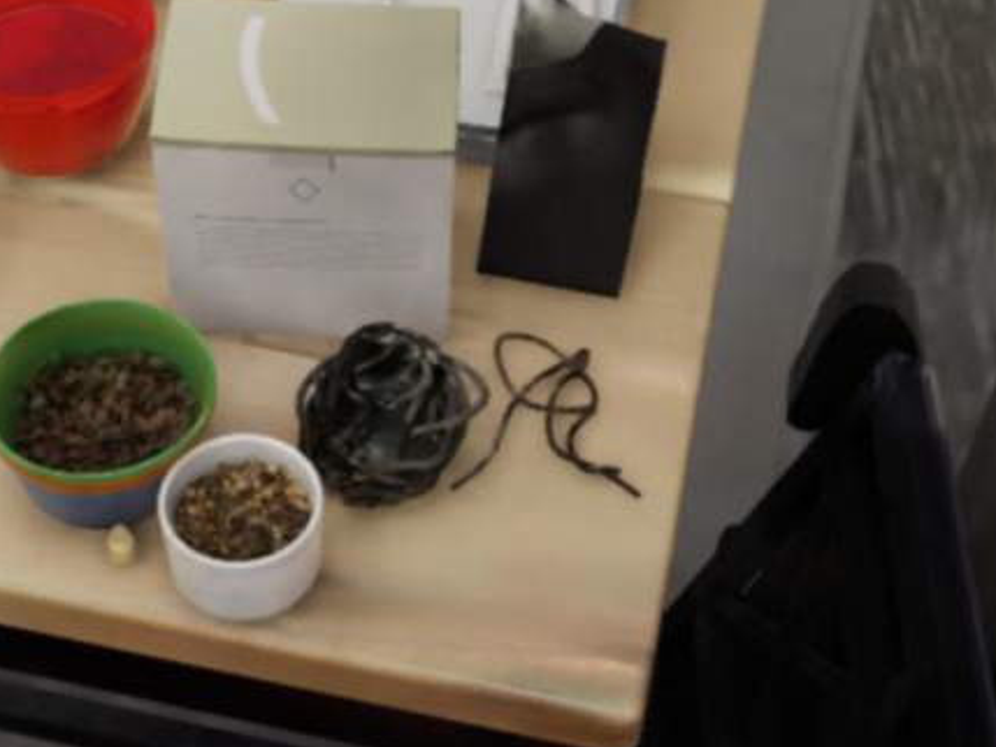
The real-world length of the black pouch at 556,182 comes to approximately 16.0 cm.
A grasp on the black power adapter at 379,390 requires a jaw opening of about 8.8 cm.
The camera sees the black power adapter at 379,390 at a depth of 102.2 cm.
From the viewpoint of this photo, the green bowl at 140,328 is 104.6 cm away.
